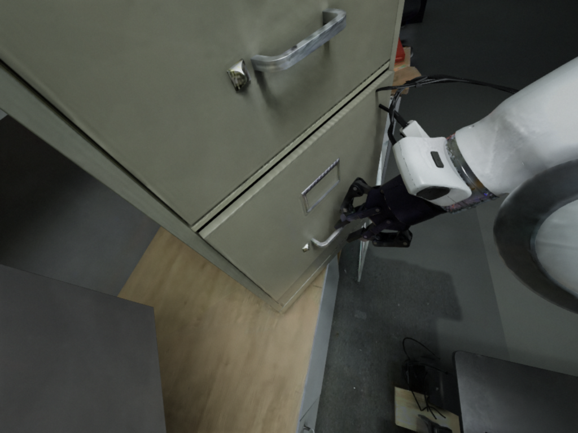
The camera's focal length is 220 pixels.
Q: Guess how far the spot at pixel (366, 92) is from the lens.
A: Estimated at 0.309 m.
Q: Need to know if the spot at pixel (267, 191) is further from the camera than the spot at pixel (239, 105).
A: Yep.
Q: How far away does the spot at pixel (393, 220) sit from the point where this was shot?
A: About 0.340 m.
